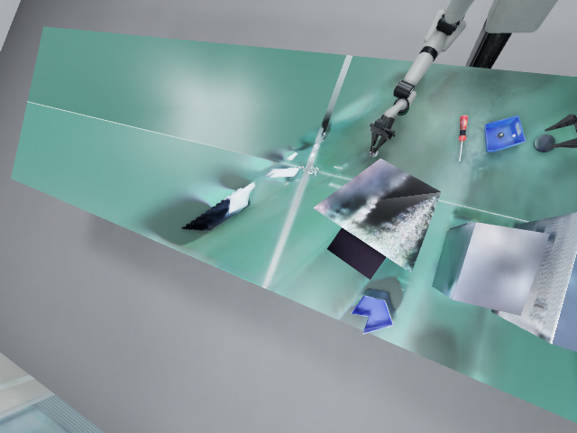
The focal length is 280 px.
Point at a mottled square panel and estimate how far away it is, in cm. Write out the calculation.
Pixel: (372, 198)
Edge pixels: (361, 240), (406, 173)
Size in pixels = √((406 − 361)² + (240 − 173)²) = 81 px
Actual size ≈ 25.5 cm
Depth = focal length × actual size / size in pixels = 280 × 25.5 / 81 = 88.1 cm
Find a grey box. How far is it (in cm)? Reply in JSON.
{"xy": [464, 262], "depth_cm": 83.8}
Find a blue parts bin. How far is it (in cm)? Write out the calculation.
Pixel: (496, 127)
Edge pixels: (498, 120), (506, 147)
Size in pixels = √((506 − 498)² + (147 − 120)²) = 28 px
Actual size ≈ 11.7 cm
Depth = focal length × actual size / size in pixels = 280 × 11.7 / 28 = 117.0 cm
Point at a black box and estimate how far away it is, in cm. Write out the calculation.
Pixel: (351, 253)
Edge pixels: (334, 237), (378, 268)
Size in pixels = √((378 − 334)² + (268 − 237)²) = 54 px
Actual size ≈ 16.9 cm
Depth = focal length × actual size / size in pixels = 280 × 16.9 / 54 = 87.6 cm
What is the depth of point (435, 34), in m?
1.07
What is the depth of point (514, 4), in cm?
94.0
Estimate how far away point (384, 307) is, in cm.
121.0
